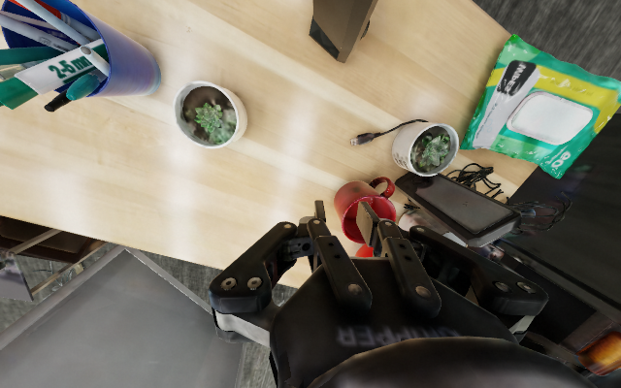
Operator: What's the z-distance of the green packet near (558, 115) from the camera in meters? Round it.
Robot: 0.30 meters.
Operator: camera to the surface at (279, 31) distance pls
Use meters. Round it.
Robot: 0.26 meters.
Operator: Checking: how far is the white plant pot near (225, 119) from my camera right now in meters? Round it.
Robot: 0.26 meters.
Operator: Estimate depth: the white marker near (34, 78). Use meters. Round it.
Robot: 0.16 meters.
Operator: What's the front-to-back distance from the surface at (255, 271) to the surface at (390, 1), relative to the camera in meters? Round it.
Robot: 0.18 meters.
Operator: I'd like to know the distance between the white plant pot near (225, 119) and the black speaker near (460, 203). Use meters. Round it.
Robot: 0.34 meters.
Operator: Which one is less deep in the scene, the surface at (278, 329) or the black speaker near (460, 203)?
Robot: The surface at (278, 329).
